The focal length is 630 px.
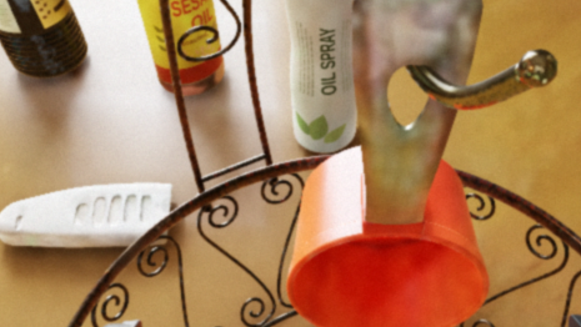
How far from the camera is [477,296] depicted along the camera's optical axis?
17.1 centimetres

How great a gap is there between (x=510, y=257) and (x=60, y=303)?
1.073ft

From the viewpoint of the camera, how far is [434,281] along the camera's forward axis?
193 millimetres

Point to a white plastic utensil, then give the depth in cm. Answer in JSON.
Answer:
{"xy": [73, 209], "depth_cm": 47.7}

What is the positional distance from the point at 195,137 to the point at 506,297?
28.5cm

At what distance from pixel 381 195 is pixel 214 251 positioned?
0.352 meters

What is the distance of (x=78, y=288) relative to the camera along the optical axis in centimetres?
46.4

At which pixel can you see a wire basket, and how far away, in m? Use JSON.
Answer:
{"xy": [271, 171], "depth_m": 0.373}

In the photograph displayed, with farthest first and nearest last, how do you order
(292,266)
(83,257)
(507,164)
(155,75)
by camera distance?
1. (155,75)
2. (507,164)
3. (83,257)
4. (292,266)

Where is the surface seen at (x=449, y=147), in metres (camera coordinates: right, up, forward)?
(0.134, 0.013, 0.526)

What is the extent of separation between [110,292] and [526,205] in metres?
0.294

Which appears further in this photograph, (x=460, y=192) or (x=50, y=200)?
(x=50, y=200)

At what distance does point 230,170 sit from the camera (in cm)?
37.2

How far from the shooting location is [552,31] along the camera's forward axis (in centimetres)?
61.1

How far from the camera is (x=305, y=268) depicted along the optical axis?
0.187m

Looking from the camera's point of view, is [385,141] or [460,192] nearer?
[385,141]

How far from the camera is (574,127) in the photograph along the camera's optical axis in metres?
0.532

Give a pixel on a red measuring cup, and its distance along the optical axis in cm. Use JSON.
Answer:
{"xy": [431, 272], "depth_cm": 19.5}

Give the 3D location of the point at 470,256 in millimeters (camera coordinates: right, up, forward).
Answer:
(45, -23, 155)

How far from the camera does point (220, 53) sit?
307 millimetres
